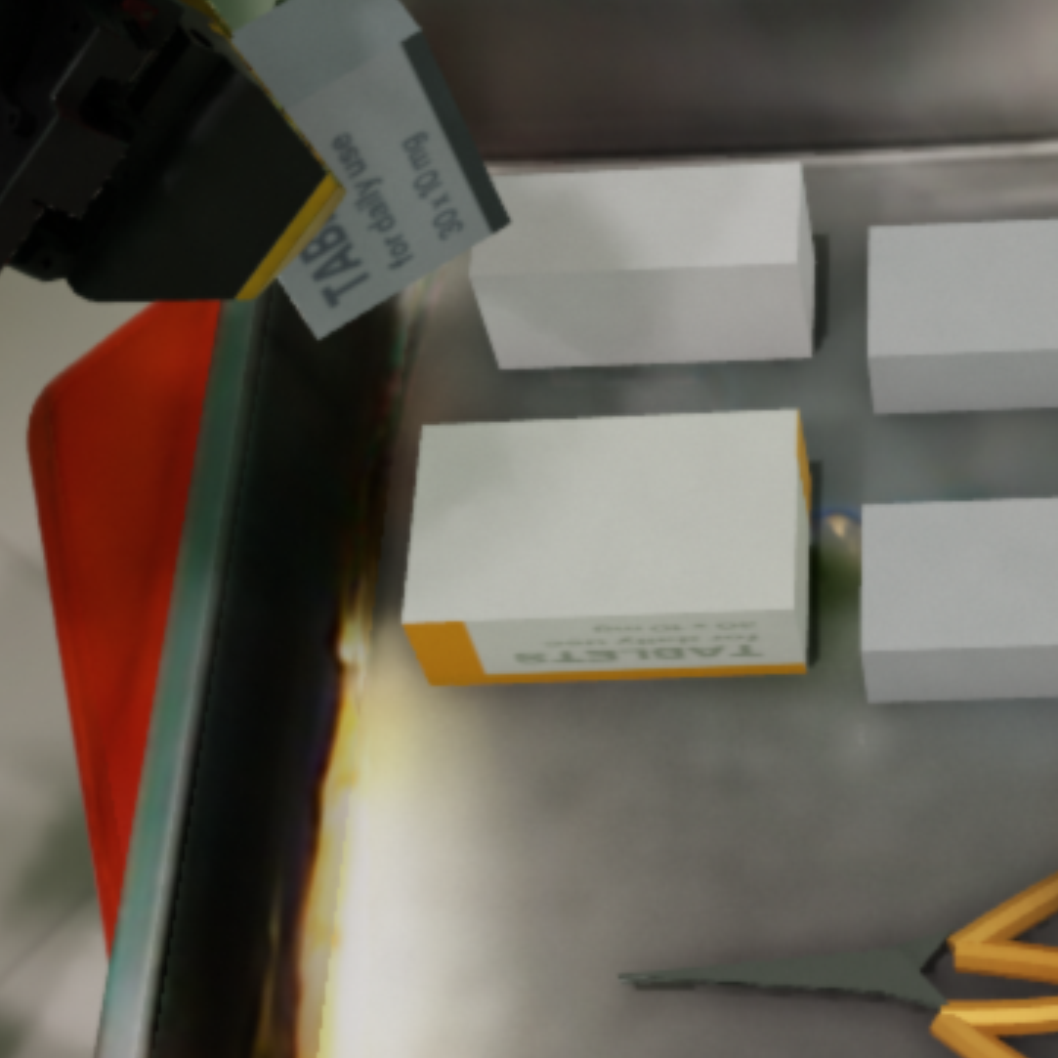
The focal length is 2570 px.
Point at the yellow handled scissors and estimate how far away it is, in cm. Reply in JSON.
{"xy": [977, 1036], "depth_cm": 63.5}
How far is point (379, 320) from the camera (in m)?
0.76
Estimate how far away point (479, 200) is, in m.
0.61
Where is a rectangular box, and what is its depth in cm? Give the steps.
Pixel: (681, 297)
Opposite edges: (469, 274), (814, 259)
Size in the image = sqrt((814 - 469)^2 + (274 - 259)^2) = 345 px
True size ≈ 9.7 cm
Depth = focal length * true size / size in the image = 2570 * 9.7 / 345 = 72.3 cm
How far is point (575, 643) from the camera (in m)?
0.69
